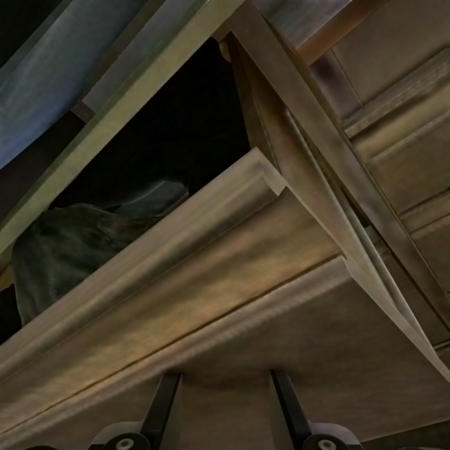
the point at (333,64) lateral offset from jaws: 8 cm to the right
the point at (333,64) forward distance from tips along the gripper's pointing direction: 9 cm
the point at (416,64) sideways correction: 14 cm to the right
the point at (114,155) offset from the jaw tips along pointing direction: 35 cm
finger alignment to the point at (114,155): 17 cm to the left; 18 cm up
